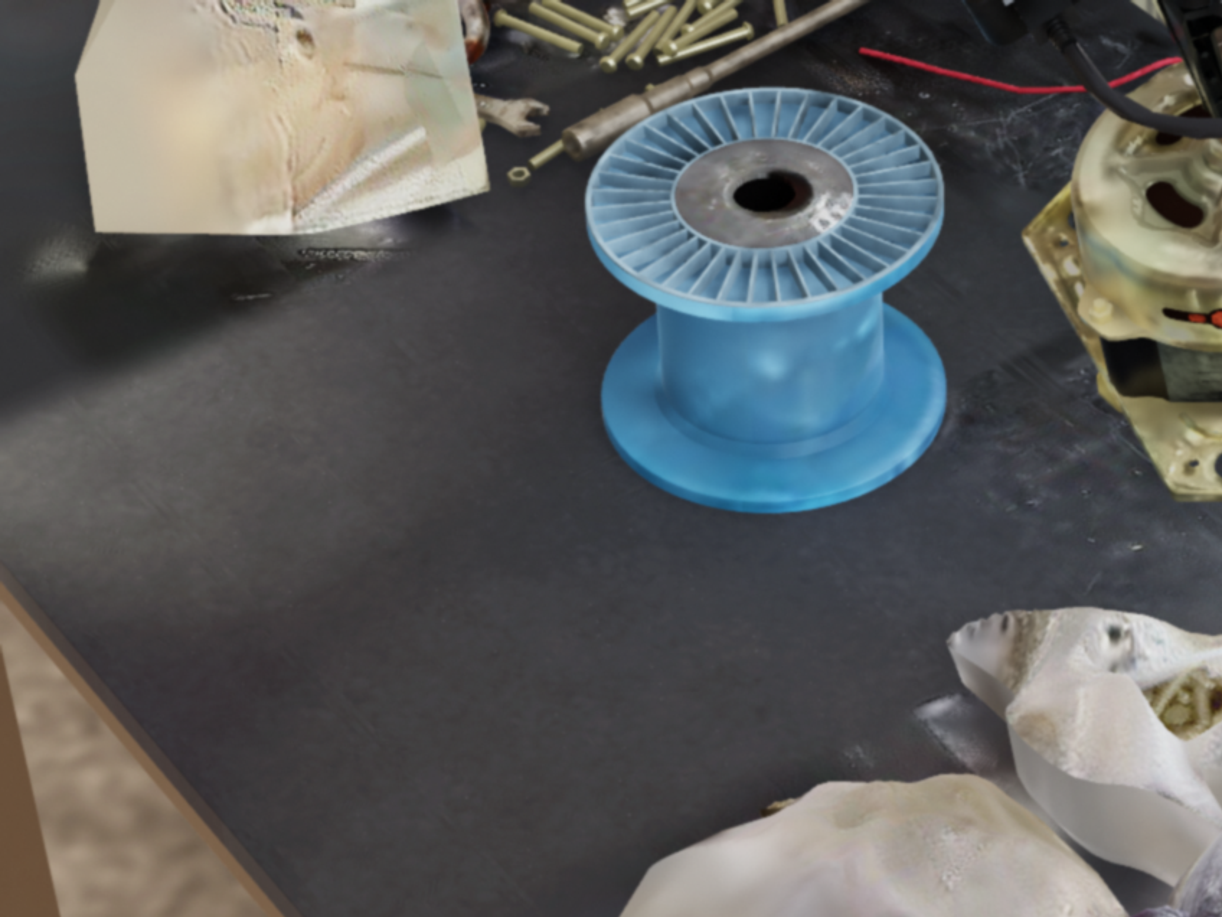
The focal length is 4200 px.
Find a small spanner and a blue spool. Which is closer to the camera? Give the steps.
Small spanner: at (507, 114), depth ≈ 164.6 cm
Blue spool: at (786, 306), depth ≈ 140.9 cm
Comparison: 140.9 < 164.6
Closer to the camera: blue spool
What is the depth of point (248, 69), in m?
1.607
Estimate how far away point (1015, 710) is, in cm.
133.4
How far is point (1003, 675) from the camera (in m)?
1.363
